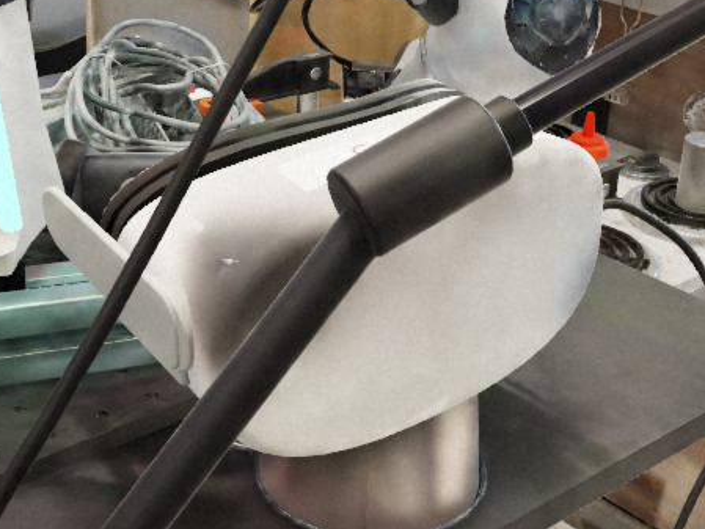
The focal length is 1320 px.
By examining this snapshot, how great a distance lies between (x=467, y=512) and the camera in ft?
1.734

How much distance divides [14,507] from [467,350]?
0.189 metres

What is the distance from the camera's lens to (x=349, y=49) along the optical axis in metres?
1.204

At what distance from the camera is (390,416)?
47.4cm

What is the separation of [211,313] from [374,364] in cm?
6.6

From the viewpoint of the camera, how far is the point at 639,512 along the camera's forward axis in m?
0.933

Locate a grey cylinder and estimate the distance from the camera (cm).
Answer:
(699,167), 111.8 cm

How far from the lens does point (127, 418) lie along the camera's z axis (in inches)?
22.10

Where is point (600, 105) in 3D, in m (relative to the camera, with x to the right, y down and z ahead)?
(0.257, -0.164, 1.358)

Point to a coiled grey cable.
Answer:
(104, 60)

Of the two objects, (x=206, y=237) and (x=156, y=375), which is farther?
(x=156, y=375)

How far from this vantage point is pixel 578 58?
845mm

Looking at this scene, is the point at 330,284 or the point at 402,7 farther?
the point at 402,7

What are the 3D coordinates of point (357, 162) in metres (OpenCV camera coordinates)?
(0.001, -0.026, 0.331)

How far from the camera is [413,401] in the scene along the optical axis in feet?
1.567

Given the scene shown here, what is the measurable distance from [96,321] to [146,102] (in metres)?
0.494

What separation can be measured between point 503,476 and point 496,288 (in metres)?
0.112

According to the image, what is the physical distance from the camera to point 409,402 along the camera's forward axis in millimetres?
476
